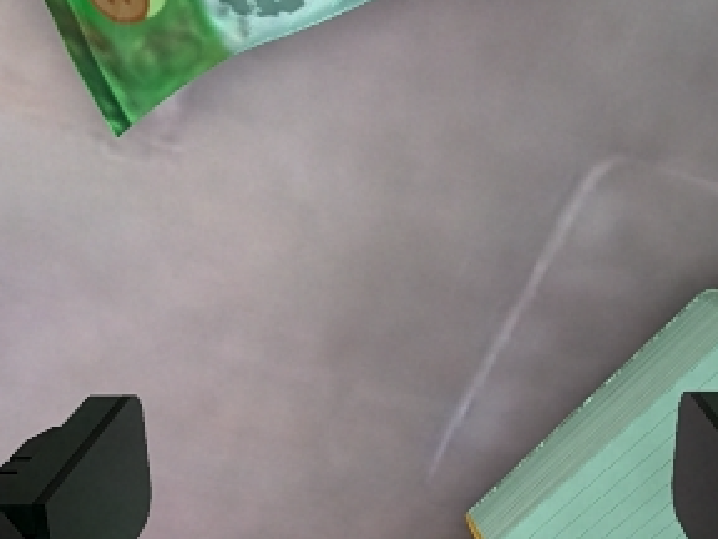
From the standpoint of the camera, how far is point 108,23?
237 mm

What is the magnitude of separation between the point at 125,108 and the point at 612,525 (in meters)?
0.222

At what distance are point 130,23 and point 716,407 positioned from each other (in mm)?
175

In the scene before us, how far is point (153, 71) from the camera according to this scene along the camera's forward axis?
0.796ft

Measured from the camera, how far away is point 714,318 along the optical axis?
0.288 meters

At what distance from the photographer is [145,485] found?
0.476ft

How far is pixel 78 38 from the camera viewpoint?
242 mm

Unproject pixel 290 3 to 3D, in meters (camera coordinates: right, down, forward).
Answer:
(-0.016, -0.064, 0.224)

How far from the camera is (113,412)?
0.133 m

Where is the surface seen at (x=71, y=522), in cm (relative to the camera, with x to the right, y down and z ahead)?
(-3.6, 3.2, 11.5)

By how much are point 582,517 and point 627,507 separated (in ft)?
0.055

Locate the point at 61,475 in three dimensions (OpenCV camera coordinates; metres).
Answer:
(-0.037, 0.026, 0.115)

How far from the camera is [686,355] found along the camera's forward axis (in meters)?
0.290

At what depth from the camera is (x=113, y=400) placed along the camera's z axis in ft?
0.453

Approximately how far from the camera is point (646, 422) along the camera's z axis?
0.297m
